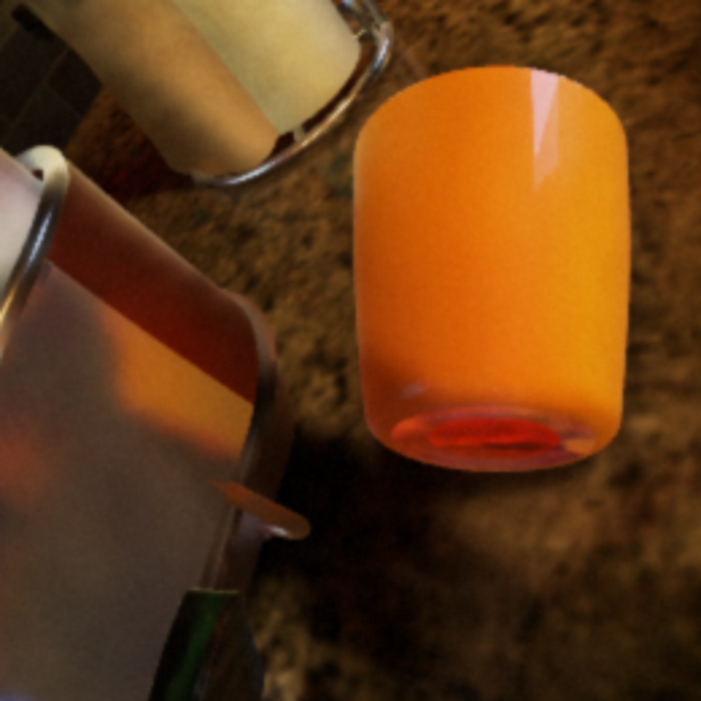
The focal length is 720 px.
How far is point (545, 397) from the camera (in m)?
0.138
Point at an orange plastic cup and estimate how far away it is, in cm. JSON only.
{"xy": [443, 268], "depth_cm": 14.5}
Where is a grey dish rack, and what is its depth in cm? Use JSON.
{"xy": [95, 475], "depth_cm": 12.6}
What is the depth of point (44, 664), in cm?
11.0
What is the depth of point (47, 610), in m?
0.112
